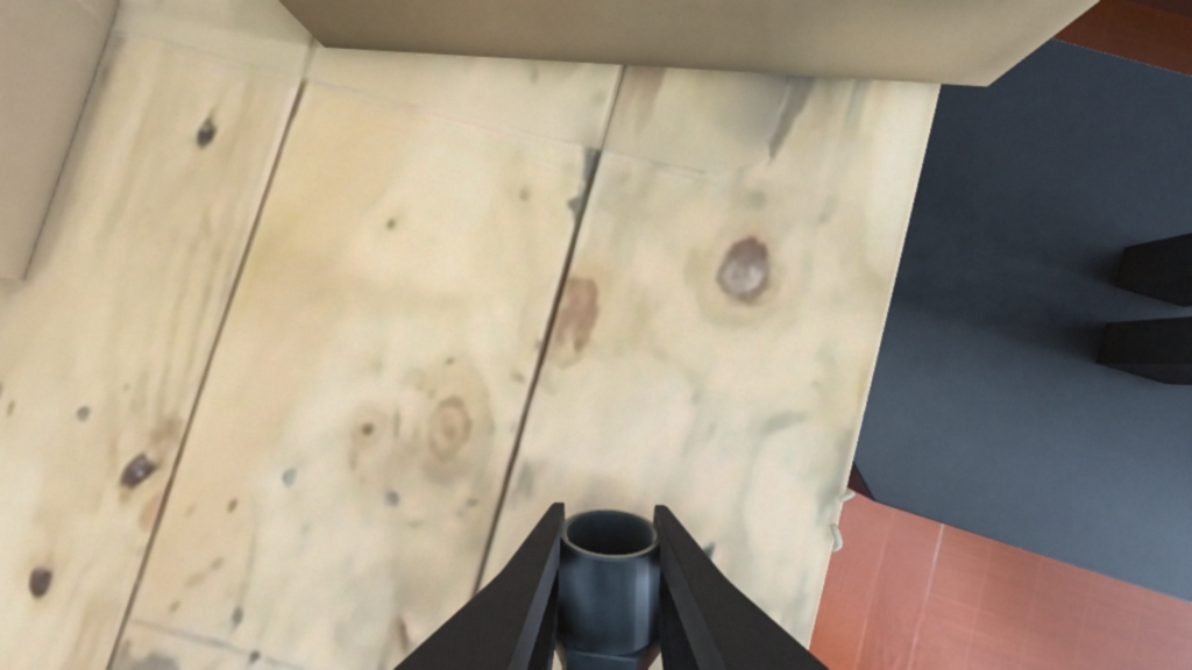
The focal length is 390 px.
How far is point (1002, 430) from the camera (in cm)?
45.5
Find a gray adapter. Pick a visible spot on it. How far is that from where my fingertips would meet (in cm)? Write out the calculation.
Where the fingertips would meet: pixel (609, 525), depth ~ 10.4 cm
Gray adapter: pixel (623, 634), depth ~ 8.4 cm
Ahead = object depth - fingertip depth = 8.4 - 10.4 = -2.0 cm
Right of the fingertips ~ 0.2 cm
Down from the fingertips ~ 1.4 cm
Distance = sqrt(ahead**2 + right**2 + down**2) = sqrt((-2.0)**2 + 0.2**2 + 1.4**2) = 2.4 cm
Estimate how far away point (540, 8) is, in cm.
10.7
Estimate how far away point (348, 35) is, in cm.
12.2
